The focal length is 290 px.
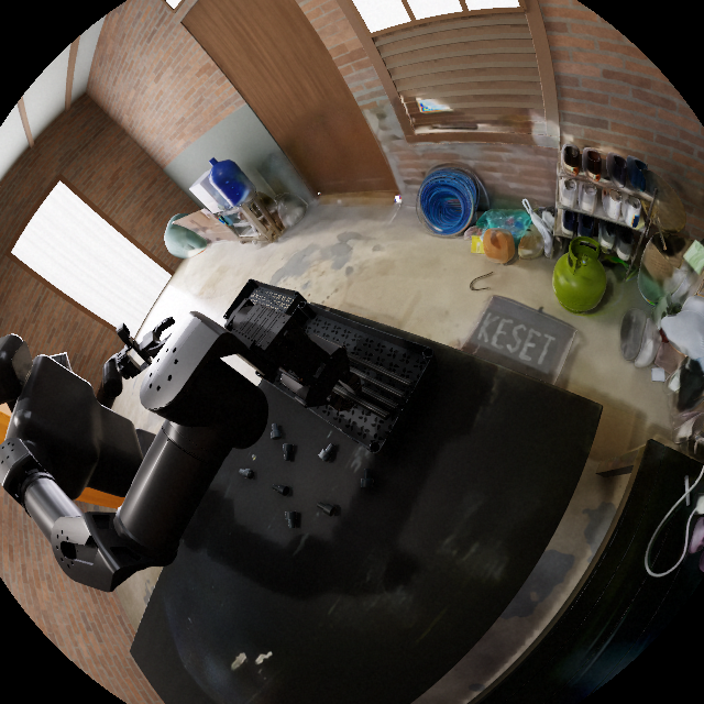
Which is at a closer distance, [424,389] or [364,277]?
[424,389]

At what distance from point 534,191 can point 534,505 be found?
1602mm

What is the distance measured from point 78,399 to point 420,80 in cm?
181.0

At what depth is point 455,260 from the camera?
1.470 meters

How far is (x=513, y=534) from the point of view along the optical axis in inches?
12.43

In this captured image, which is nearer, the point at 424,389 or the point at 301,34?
the point at 424,389

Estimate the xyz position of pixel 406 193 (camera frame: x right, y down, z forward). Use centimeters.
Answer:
(37.0, -108.1, 173.0)

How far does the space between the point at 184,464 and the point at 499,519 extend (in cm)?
41.4

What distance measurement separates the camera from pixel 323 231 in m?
2.135

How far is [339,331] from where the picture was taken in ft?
1.960

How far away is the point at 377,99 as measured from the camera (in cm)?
113.0

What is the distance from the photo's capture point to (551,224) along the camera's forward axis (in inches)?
46.59

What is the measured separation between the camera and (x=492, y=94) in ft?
2.684

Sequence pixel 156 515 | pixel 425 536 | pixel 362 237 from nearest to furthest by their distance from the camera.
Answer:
1. pixel 156 515
2. pixel 425 536
3. pixel 362 237

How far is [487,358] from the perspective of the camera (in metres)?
1.159

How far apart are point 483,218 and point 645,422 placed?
135.4 cm

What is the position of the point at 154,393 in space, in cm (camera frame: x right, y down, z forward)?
(-16.4, 3.4, 19.9)
